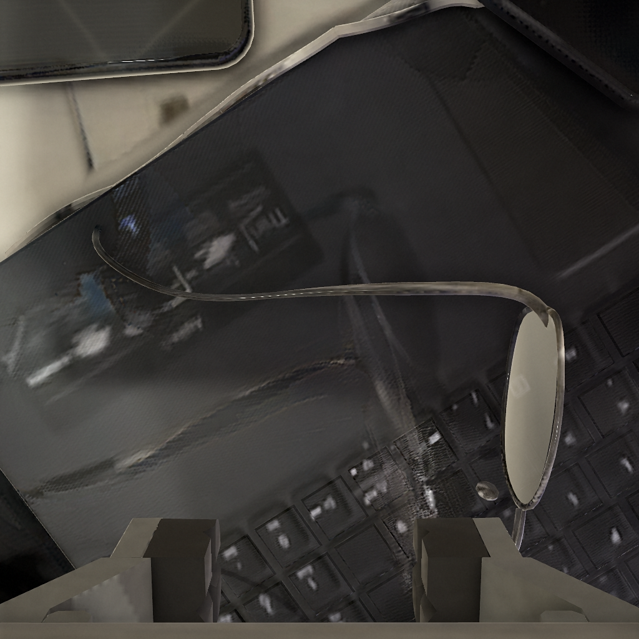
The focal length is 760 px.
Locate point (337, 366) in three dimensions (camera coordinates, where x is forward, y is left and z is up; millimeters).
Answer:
(223, -5, -14)

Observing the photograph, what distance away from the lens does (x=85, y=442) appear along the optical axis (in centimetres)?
22.5

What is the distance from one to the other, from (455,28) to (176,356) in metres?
0.12

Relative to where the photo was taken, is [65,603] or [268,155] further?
[268,155]

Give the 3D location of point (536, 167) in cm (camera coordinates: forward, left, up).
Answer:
(21.5, -6.1, 4.3)

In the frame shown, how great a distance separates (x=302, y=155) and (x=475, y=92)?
0.05 m

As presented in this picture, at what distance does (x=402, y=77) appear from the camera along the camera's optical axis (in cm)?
21.0

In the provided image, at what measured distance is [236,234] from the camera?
0.22 metres

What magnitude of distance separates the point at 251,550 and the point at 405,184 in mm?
119

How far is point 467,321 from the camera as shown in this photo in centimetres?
22.2

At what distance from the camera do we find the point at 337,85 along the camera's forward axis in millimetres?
210

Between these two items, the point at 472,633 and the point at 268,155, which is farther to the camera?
the point at 268,155

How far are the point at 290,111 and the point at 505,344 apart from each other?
0.09 metres

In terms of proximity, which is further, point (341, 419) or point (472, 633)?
point (341, 419)

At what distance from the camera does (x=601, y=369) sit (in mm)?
224

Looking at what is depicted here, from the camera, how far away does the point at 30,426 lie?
22.4 centimetres

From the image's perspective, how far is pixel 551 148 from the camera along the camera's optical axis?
21.4cm
